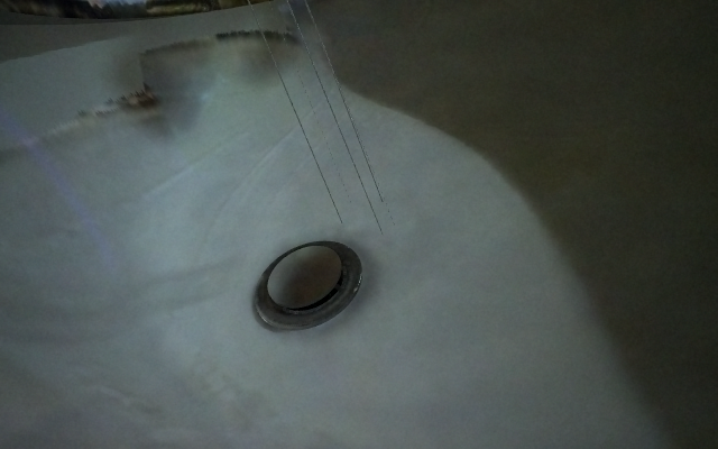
[INFO] sensor-to-sink drain stopper @ x=295, y=283 distance: 13.0 centimeters.
[INFO] spatial distance point x=331, y=275 to the sink drain stopper @ x=295, y=283: 1.8 centimeters.
[INFO] nearer to lens (point x=110, y=21 / point x=314, y=292): Point x=314, y=292.
[INFO] depth reading for point x=269, y=300: 13.3 centimeters.
[INFO] distance camera to point x=265, y=299: 13.3 centimeters.
